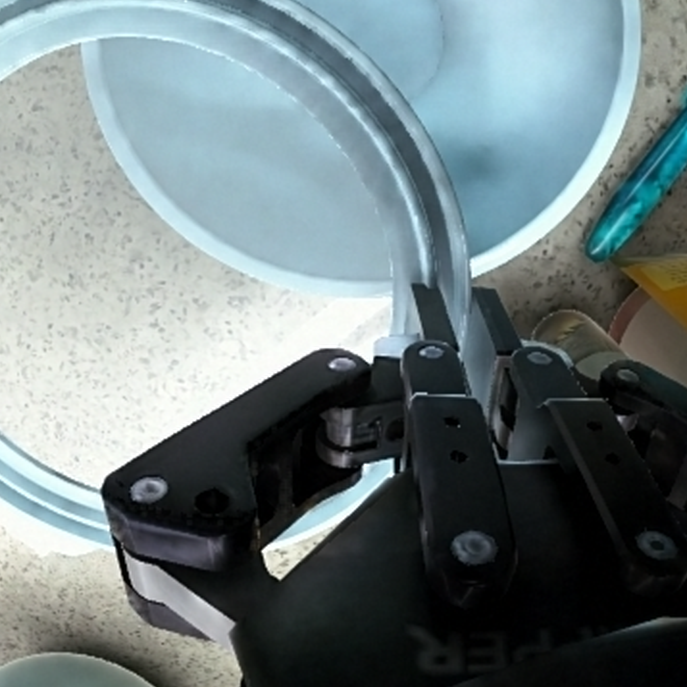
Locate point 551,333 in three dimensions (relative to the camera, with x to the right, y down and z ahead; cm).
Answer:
(9.9, -0.4, 29.0)

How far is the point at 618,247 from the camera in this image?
0.968ft

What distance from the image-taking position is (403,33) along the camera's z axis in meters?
0.250

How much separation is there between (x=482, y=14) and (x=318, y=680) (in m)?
0.250

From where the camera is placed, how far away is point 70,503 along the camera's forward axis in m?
0.207

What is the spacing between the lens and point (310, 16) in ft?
0.420

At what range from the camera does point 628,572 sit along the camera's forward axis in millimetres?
73

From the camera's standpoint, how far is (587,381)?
0.130 metres

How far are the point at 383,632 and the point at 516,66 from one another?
22.7cm

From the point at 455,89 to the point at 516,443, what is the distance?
0.183 m

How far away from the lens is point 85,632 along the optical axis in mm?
408

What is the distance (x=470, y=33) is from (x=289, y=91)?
0.448 ft

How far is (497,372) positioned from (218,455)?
0.225 ft

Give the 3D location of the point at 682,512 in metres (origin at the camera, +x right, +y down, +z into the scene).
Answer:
(0.054, 0.027, 0.089)

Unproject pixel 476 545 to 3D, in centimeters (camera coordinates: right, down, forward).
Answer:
(1.6, 2.5, 7.5)

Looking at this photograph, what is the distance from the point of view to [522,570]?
7.8 centimetres

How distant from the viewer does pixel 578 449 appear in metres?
0.093

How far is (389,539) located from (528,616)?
2.2 cm
